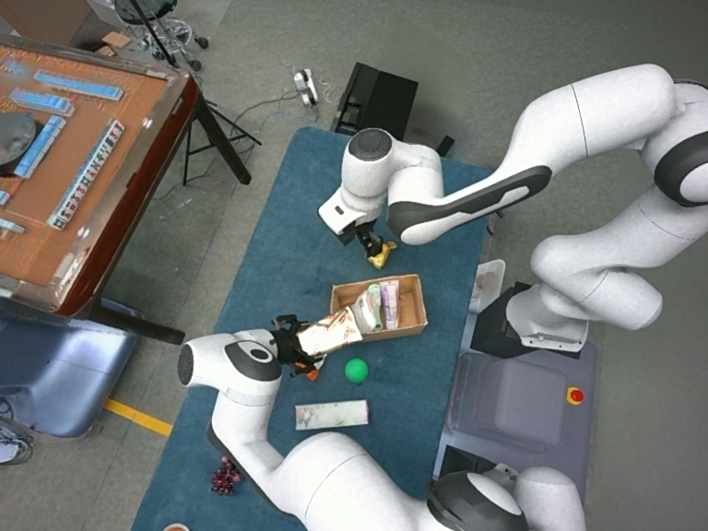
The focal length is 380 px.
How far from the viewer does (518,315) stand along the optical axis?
1.06 m

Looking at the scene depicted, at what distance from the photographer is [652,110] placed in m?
0.49

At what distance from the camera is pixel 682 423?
5.479ft

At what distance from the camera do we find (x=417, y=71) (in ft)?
7.85

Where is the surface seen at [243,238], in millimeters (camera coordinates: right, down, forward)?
(-598, -148, 2088)

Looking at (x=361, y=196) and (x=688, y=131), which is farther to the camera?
(x=361, y=196)

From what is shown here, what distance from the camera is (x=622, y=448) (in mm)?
1653

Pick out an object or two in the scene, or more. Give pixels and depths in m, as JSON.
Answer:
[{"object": "mahjong tiles", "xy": [90, 174], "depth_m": 1.341}, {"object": "long white box", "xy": [357, 410], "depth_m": 1.018}]

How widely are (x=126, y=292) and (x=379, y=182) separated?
1873mm

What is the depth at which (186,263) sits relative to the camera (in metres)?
2.06

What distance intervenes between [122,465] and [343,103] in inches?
85.82

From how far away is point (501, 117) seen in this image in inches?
88.34

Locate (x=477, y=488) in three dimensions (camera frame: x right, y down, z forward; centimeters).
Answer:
(13.9, 25.2, 43.5)

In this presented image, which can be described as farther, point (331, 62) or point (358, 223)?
point (331, 62)

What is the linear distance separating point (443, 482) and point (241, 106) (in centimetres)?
243.2

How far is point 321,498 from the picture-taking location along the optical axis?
43.2 centimetres

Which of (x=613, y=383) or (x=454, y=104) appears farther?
(x=454, y=104)

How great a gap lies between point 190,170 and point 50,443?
5.041 ft
